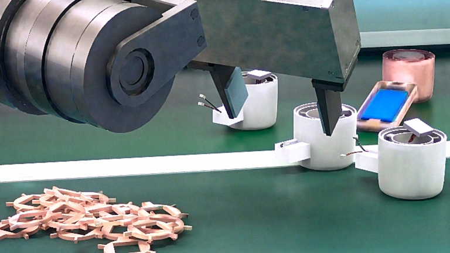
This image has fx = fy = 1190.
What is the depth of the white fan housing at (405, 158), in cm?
109.4
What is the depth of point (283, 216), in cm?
103.8
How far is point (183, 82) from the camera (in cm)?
152.3
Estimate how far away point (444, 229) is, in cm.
100.3
